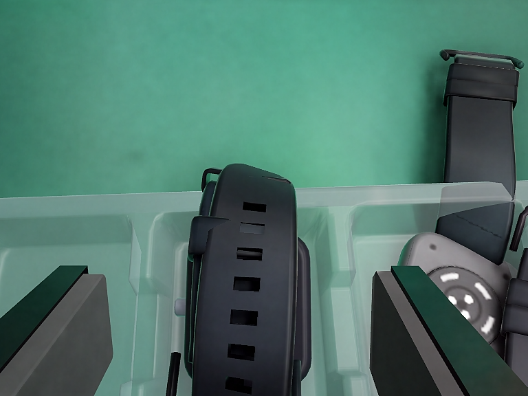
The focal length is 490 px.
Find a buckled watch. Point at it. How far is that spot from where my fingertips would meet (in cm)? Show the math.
Where the fingertips would meet: pixel (239, 315), depth: about 7.3 cm
Buckled watch: pixel (260, 338), depth: about 9.4 cm
Forward = object depth - fingertip depth = 9.4 - 7.3 = 2.1 cm
Right of the fingertips: about 0.3 cm
Down from the fingertips: about 1.0 cm
Straight-line distance = sqrt(forward^2 + right^2 + down^2) = sqrt(2.1^2 + 0.3^2 + 1.0^2) = 2.3 cm
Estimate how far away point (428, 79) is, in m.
0.19
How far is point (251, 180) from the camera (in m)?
0.12
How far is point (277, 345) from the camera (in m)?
0.09
